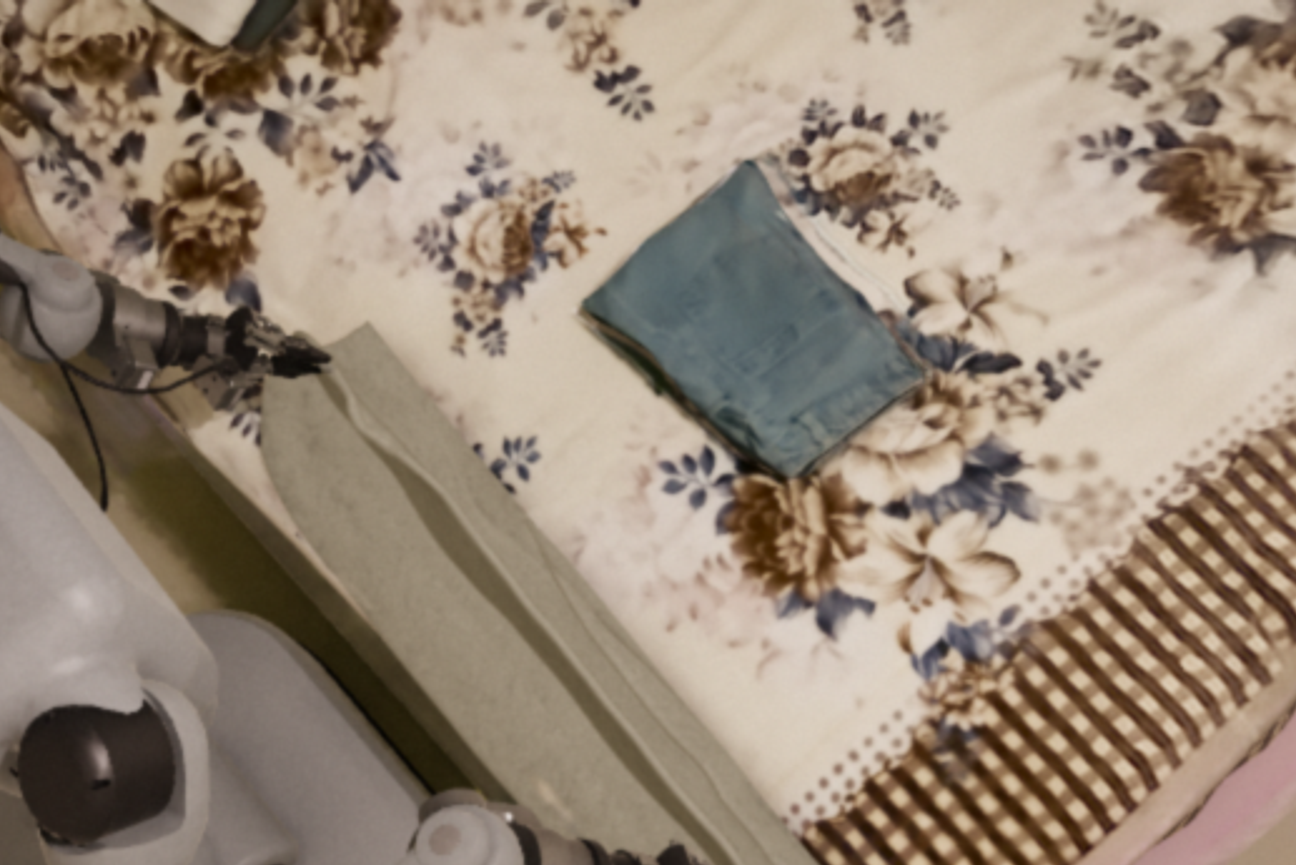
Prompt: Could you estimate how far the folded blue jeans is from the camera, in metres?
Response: 1.97 m

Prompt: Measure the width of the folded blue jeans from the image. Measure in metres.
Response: 0.22 m

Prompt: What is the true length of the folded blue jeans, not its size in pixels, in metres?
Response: 0.32 m

